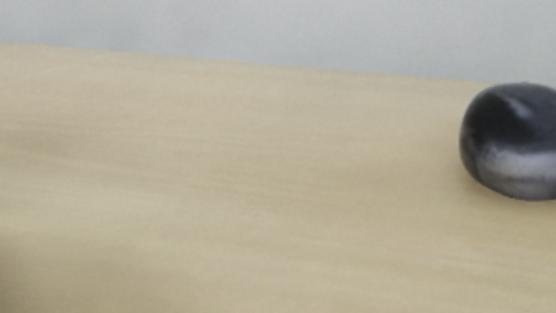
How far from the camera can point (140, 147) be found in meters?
0.780

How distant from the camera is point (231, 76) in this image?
889mm

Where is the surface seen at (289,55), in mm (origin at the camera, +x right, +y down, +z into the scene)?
(9, -85, 1012)

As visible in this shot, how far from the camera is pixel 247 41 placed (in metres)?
1.021

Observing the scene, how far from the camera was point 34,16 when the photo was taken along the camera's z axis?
1091mm

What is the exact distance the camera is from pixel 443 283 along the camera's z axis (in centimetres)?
60.8

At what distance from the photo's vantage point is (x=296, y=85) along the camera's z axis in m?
0.865

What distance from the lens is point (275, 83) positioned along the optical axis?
870mm

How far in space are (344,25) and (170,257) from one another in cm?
39.0

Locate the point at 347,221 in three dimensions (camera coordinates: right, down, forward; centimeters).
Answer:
(3.9, 3.7, 67.2)

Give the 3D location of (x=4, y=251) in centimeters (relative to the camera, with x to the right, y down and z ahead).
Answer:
(-15.3, 5.4, 65.9)

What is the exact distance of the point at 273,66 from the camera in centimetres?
90.4

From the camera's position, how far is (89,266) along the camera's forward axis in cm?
64.0
